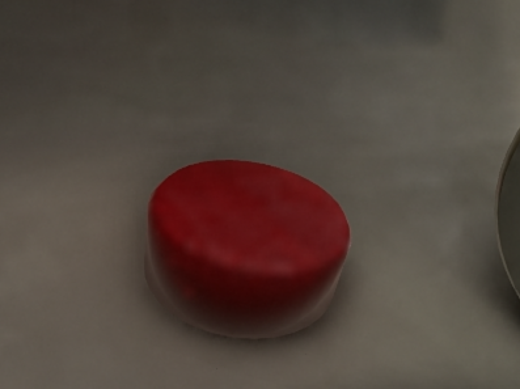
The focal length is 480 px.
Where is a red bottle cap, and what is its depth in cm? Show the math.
Location: (288, 246)
Endpoints: (145, 242), (345, 256)
Apparent size = √((345 - 145)² + (256 - 242)²) = 200 px
Real size ≈ 3.1 cm
Depth = focal length × real size / apparent size = 480 × 3.1 / 200 = 7.4 cm
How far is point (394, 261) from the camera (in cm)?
10.3
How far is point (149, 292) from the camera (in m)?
0.077
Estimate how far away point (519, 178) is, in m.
0.083
